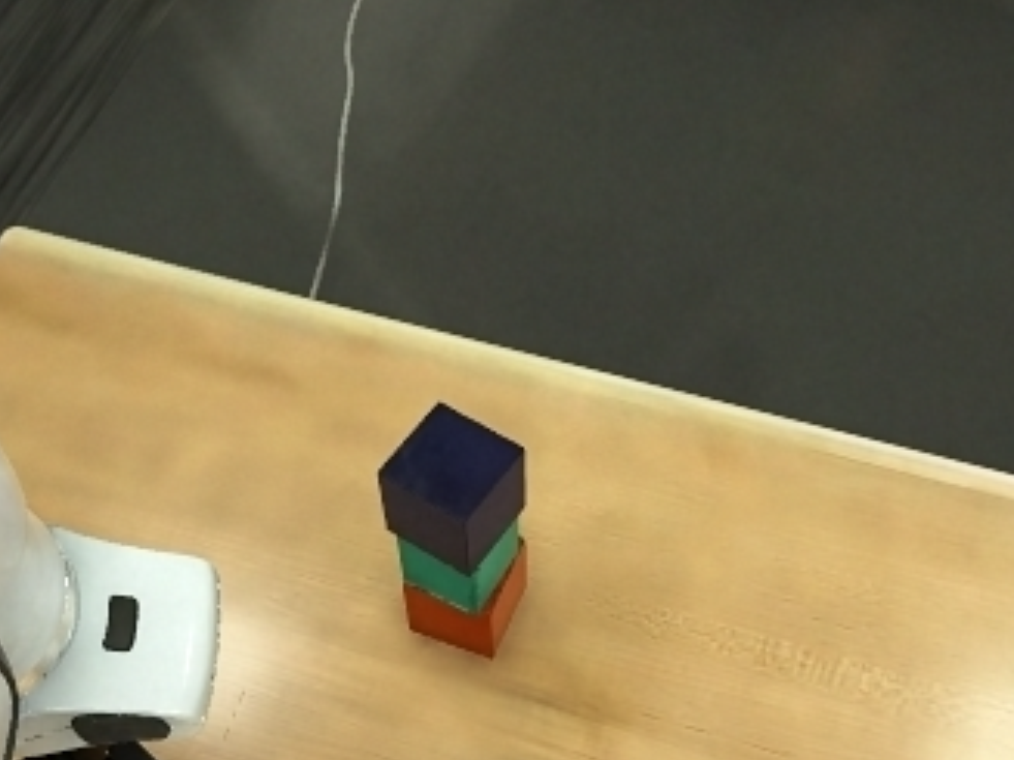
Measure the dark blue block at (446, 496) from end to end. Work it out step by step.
Actual size ≈ 6.9 cm
Opposite edges: (416, 548), (488, 428)
Size in the image = sqrt((488 - 416)^2 + (548 - 428)^2) = 140 px
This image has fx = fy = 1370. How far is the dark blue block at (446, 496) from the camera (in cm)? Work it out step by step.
Depth = focal length * actual size / size in the image = 1370 * 6.9 / 140 = 67.5 cm
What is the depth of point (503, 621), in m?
0.737
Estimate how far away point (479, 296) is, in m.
2.194
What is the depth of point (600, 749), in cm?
71.6
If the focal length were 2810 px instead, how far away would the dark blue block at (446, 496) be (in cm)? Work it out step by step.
Depth = focal length * actual size / size in the image = 2810 * 6.9 / 140 = 138.5 cm
